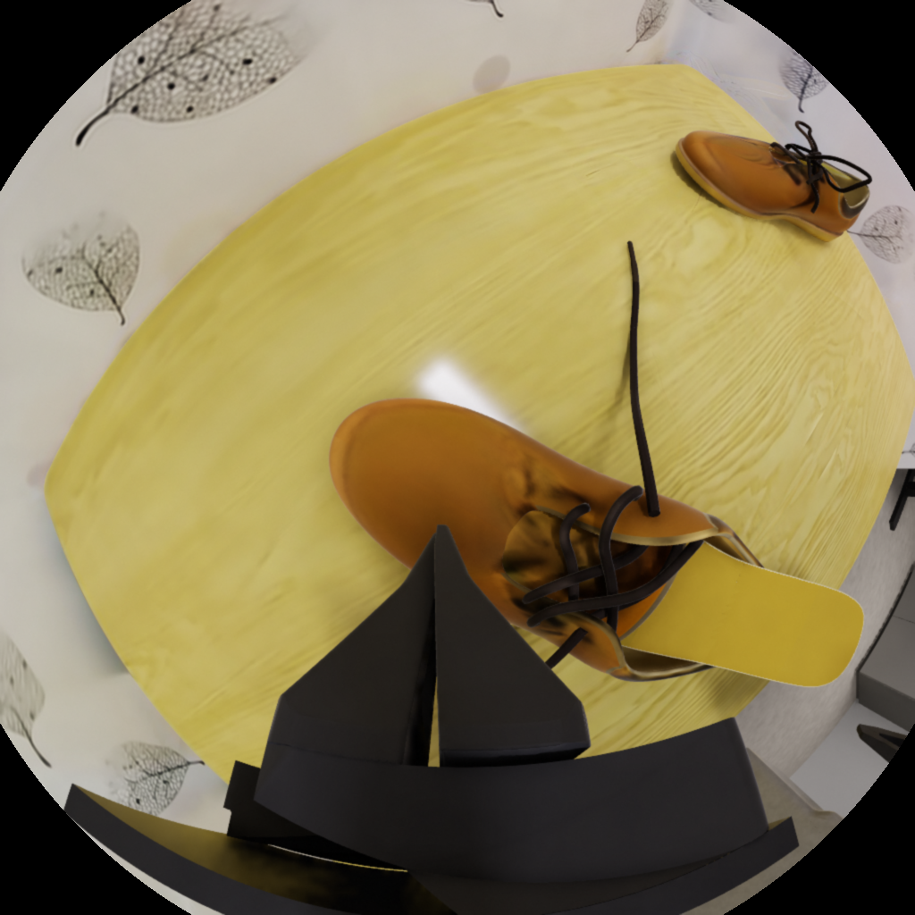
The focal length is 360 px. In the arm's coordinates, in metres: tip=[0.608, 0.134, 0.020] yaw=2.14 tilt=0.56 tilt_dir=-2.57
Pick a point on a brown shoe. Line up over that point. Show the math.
Brown shoe: pixel (759, 188)
Where the gripper would land: (444, 521)
Gap right in the image ≈ 0.263 m
Gap up in the image ≈ 0.270 m
Image right, in the arm's axes = (cos(yaw), sin(yaw)) = (cos(2.14), sin(2.14)) = (-0.539, 0.842)
Image up, in the arm's axes = (-sin(yaw), cos(yaw)) = (-0.842, -0.539)
Move = gap right · image right + gap up · image up = 0.263 · (-0.539, 0.842) + 0.270 · (-0.842, -0.539) = (-0.369, 0.076) m
New position = tip + move = (0.608, 0.134) + (-0.369, 0.076) = (0.239, 0.210) m
Distance to move = √((-0.369)² + 0.076²) = 0.377 m
Already lined up (within 0.02 m)? 0.377 ≥ 0.02, so no
